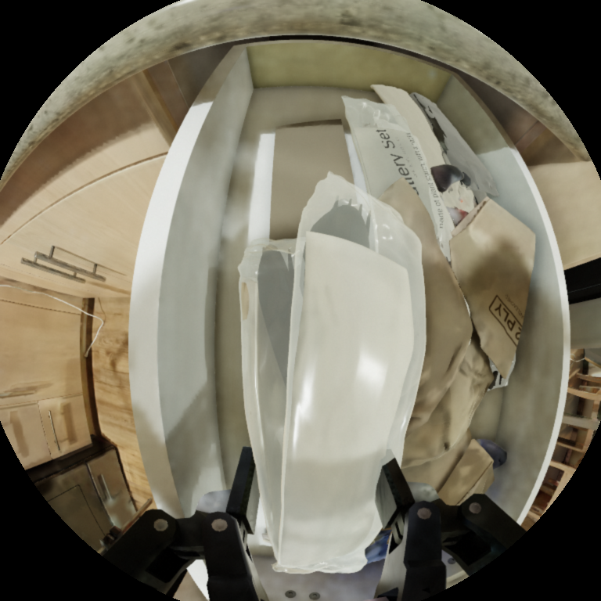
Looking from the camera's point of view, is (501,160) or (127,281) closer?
(501,160)

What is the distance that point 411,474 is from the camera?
0.097m

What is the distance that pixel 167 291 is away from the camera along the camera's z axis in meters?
0.076

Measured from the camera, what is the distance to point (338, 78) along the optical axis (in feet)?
0.492

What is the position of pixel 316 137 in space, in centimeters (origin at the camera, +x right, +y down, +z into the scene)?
(1.2, -12.0, 13.3)

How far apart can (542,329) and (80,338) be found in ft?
5.131

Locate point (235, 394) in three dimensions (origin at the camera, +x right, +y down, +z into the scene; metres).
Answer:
(-0.038, 0.055, 0.119)

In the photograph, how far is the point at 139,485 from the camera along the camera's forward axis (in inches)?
27.65

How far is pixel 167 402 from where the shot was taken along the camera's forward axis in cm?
6.9

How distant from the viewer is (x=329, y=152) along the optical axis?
0.129 m

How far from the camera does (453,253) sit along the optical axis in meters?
0.110

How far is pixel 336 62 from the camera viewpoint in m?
0.130

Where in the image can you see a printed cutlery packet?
(380, 128)

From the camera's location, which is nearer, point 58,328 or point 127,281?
point 127,281

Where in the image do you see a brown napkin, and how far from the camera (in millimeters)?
[497, 268], 101 millimeters

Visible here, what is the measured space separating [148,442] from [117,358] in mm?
1159

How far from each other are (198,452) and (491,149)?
0.296 metres

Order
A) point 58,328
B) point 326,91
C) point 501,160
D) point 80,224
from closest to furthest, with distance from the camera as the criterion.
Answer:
1. point 501,160
2. point 326,91
3. point 80,224
4. point 58,328

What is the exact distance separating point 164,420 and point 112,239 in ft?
1.101

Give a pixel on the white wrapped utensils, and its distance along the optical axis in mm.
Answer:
(347,241), 69 mm
